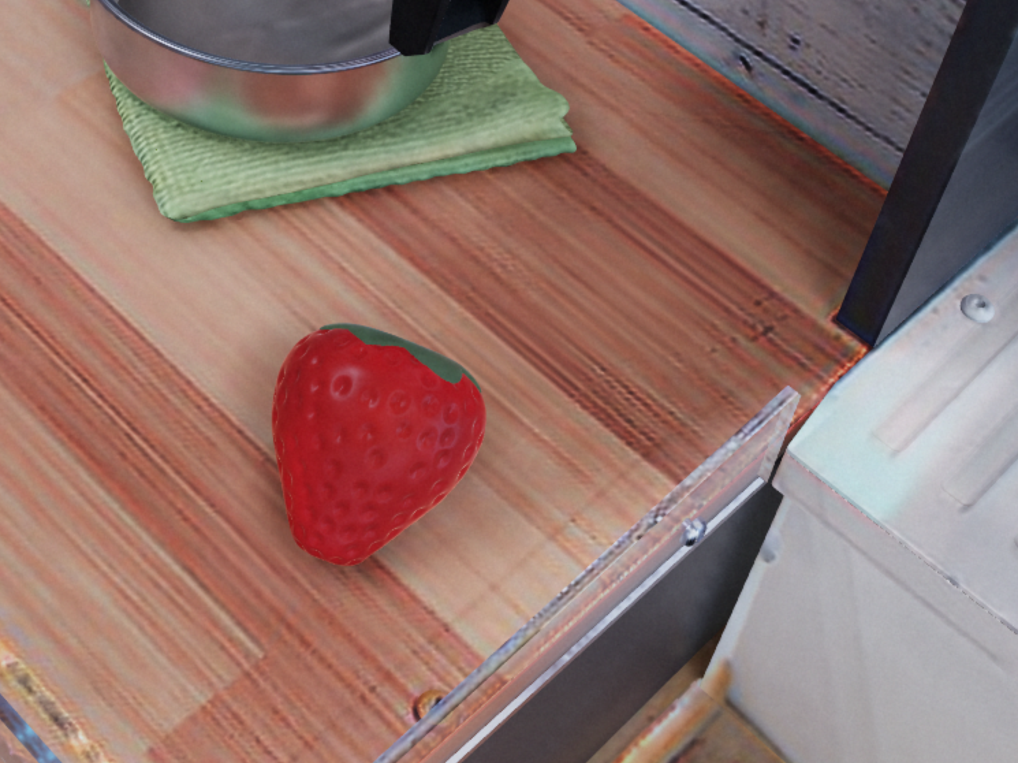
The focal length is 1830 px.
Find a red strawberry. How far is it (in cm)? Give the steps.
Position in the image: (361, 416)
Opposite edges: (323, 560), (406, 339)
Size in pixels = sqrt((406 - 323)**2 + (560 - 339)**2) = 236 px
True size ~ 4.5 cm
Depth = focal length * true size / size in pixels = 1830 * 4.5 / 236 = 34.9 cm
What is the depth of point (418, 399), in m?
0.346
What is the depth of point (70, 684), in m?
0.339
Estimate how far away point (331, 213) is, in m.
0.427
